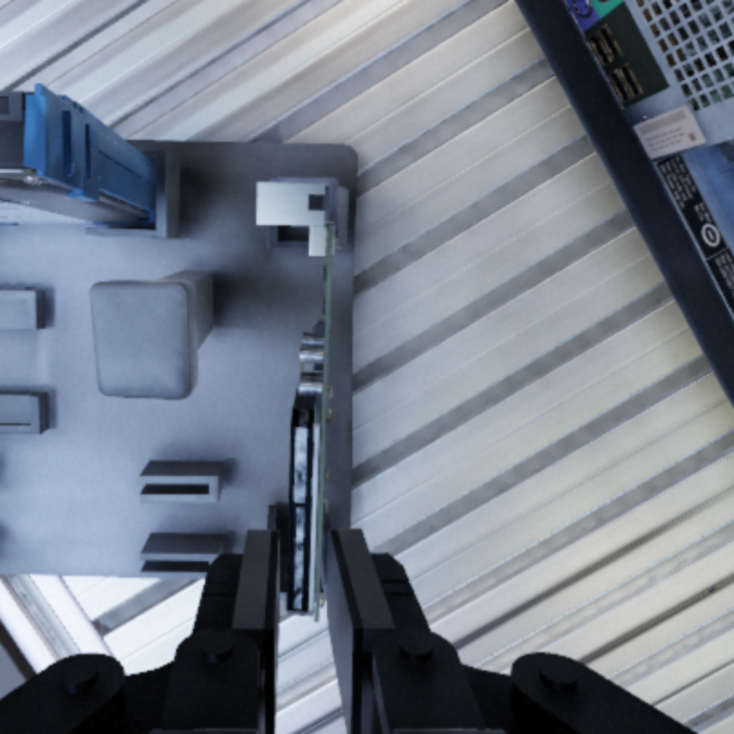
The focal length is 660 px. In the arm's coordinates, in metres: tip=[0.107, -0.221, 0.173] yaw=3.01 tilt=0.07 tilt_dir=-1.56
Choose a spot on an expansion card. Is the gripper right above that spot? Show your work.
Expansion card: pixel (309, 527)
Spot straight below the gripper: (295, 450)
Offset right in the image ~ 0.006 m
Offset up in the image ~ -0.028 m
Image right, in the arm's axes = (cos(yaw), sin(yaw)) = (cos(3.01), sin(3.01)) = (-0.991, 0.131)
Image up, in the arm's axes = (-sin(yaw), cos(yaw)) = (-0.131, -0.991)
Move = offset right * image right + offset up * image up = 0.006 * (-0.991, 0.131) + (-0.028) * (-0.131, -0.991) = (-0.002, 0.029) m
New position = tip + move = (0.107, -0.221) + (-0.002, 0.029) = (0.105, -0.192) m
Length of the move = sqrt((-0.002)**2 + 0.029**2) = 0.029 m
Lined up (within 0.02 m)? 0.029 >= 0.02, so no
